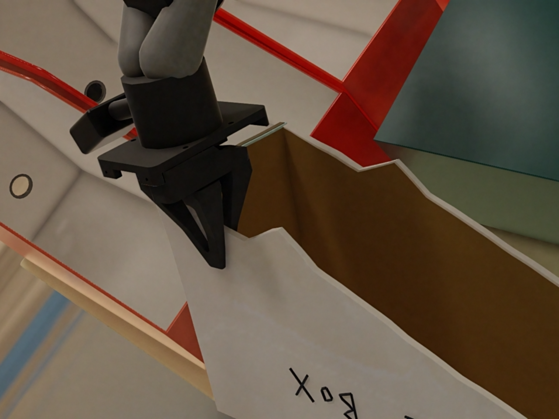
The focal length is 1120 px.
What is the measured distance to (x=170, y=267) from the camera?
42.65 inches

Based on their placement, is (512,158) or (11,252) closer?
(512,158)

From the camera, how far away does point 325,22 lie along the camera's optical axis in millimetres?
1146

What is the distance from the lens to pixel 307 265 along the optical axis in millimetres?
707

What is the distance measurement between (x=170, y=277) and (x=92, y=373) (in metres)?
1.18

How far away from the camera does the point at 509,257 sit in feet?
2.41

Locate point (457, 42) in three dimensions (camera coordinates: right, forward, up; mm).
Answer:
(137, 864, 129)

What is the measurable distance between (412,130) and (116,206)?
43.5 cm

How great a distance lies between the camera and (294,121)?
41.56 inches

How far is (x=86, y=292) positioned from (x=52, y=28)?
29.7 centimetres

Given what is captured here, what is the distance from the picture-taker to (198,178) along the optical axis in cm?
71.6

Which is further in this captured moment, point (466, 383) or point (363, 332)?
point (363, 332)

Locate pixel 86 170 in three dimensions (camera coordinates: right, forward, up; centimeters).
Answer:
(-21.2, 122.9, 4.3)

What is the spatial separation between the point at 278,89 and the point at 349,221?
20.3 centimetres

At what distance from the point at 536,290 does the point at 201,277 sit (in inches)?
9.30

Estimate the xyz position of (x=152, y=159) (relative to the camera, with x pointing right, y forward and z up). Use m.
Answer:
(-0.080, 0.704, 0.031)

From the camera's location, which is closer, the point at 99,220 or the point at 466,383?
the point at 466,383

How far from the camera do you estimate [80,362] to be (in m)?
2.23

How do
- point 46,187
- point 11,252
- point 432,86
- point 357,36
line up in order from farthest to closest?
point 11,252 → point 46,187 → point 357,36 → point 432,86

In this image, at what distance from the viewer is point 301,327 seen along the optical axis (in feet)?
2.44

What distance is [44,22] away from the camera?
1.15 m

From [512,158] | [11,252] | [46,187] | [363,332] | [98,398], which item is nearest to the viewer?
[363,332]

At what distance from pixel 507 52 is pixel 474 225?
6.14 inches
